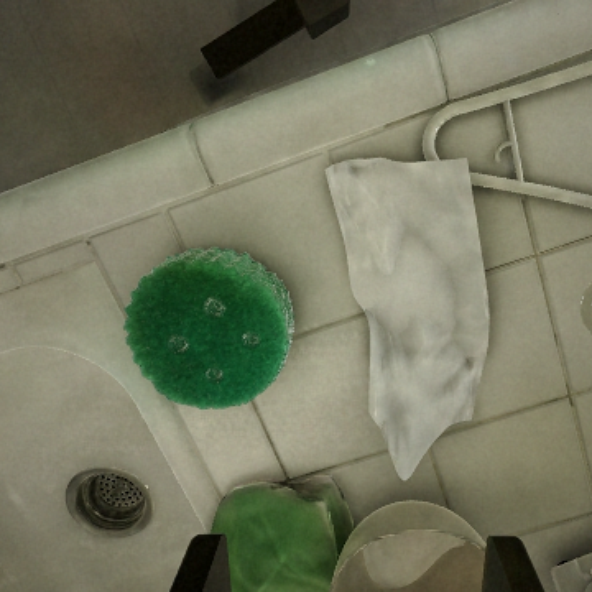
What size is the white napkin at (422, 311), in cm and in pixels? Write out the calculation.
True size ~ 18.8 cm
Opposite edges: (395, 161), (444, 429)
Apparent size = sqrt((444 - 395)**2 + (429 - 161)**2) = 272 px
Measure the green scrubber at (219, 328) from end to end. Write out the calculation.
True size ~ 10.2 cm
Opposite edges: (123, 328), (294, 328)
Apparent size = 294 - 123 = 171 px
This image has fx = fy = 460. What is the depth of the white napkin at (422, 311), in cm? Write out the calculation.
Depth = focal length * true size / apparent size = 460 * 18.8 / 272 = 31.8 cm
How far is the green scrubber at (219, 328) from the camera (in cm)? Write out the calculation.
Depth = focal length * true size / apparent size = 460 * 10.2 / 171 = 27.4 cm
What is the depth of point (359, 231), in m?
0.300
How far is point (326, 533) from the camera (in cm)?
35.2
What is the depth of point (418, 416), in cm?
31.4
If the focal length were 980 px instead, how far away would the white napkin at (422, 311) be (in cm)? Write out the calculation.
Depth = focal length * true size / apparent size = 980 * 18.8 / 272 = 67.7 cm
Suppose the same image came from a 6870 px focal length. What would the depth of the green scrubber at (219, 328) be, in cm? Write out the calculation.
Depth = focal length * true size / apparent size = 6870 * 10.2 / 171 = 409.8 cm
